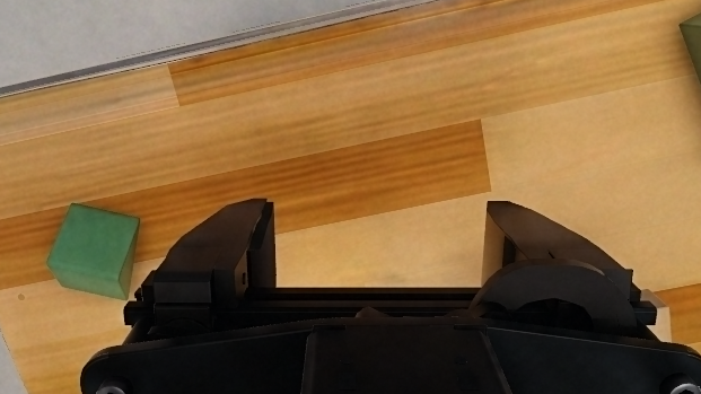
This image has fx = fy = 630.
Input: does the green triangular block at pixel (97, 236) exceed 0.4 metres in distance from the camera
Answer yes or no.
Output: No.
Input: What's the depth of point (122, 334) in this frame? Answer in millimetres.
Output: 279 millimetres.
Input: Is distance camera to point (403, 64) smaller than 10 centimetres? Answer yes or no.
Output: No.
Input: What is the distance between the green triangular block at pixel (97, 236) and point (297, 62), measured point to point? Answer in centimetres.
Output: 10.7 centimetres.
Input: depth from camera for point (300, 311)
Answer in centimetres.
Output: 11.7 centimetres.
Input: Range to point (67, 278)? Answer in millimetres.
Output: 258 millimetres.
